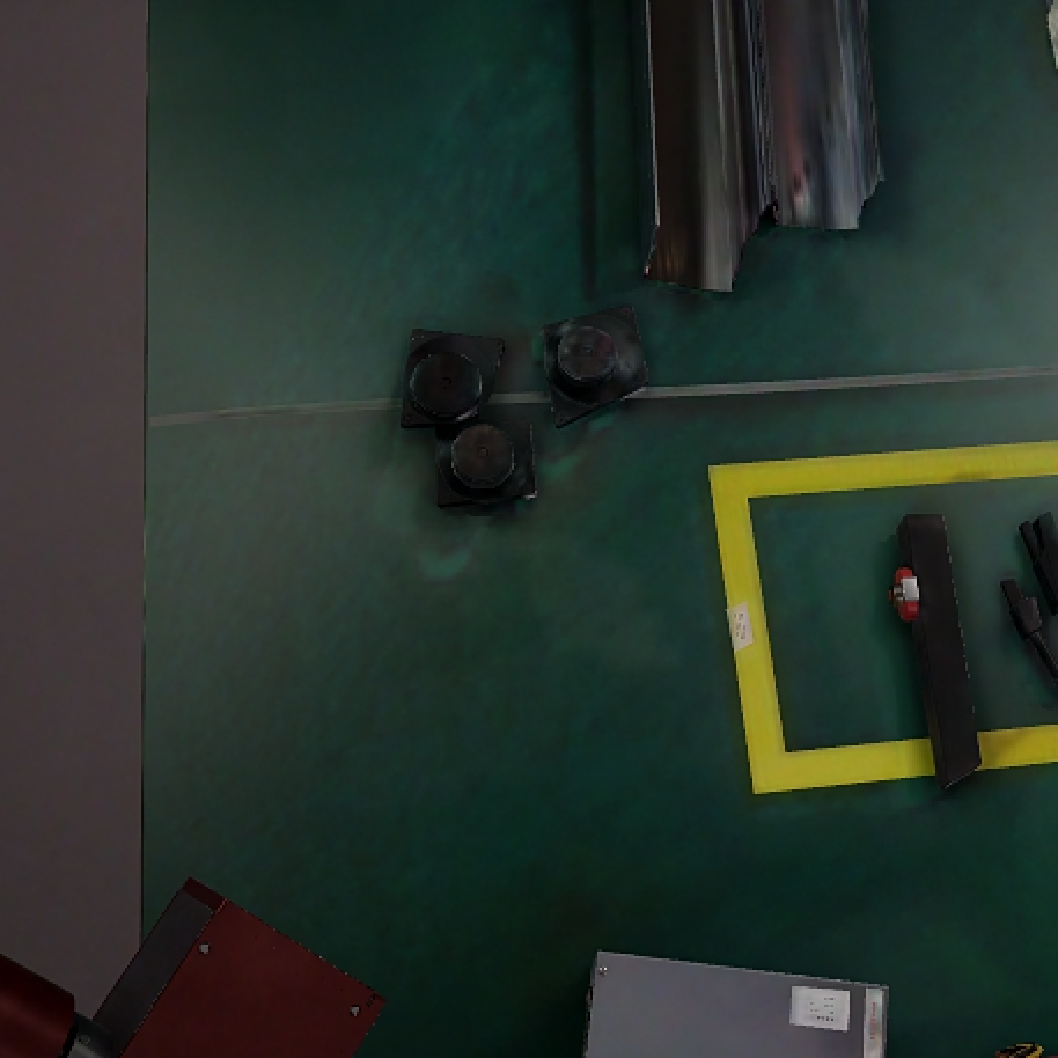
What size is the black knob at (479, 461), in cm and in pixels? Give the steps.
Actual size ≈ 5.8 cm
Edges: (435, 465), (534, 457)
Size in the image = sqrt((534 - 435)^2 + (465 - 457)^2) = 99 px
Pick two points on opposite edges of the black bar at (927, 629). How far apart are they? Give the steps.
Actual size ≈ 15.4 cm
Edges: (909, 513), (951, 782)
Size in the image = sqrt((951 - 909)^2 + (782 - 513)^2) = 272 px
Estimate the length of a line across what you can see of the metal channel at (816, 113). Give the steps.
Actual size ≈ 6.7 cm
Edges: (766, 118), (877, 109)
Size in the image = sqrt((877 - 766)^2 + (118 - 109)^2) = 111 px
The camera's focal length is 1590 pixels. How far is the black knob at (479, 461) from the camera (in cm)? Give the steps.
Depth = focal length * actual size / size in the image = 1590 * 5.8 / 99 = 93.2 cm
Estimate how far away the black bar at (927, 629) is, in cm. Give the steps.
Depth = focal length * actual size / size in the image = 1590 * 15.4 / 272 = 90.0 cm
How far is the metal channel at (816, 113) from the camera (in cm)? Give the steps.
Depth = focal length * actual size / size in the image = 1590 * 6.7 / 111 = 96.0 cm
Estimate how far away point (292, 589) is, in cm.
91.0
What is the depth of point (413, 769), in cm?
87.9
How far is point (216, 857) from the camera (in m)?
0.860
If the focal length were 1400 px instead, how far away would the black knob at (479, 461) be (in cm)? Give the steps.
Depth = focal length * actual size / size in the image = 1400 * 5.8 / 99 = 82.0 cm
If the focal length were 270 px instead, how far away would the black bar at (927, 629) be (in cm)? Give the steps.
Depth = focal length * actual size / size in the image = 270 * 15.4 / 272 = 15.3 cm
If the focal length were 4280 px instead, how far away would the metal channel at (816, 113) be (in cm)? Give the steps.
Depth = focal length * actual size / size in the image = 4280 * 6.7 / 111 = 258.3 cm
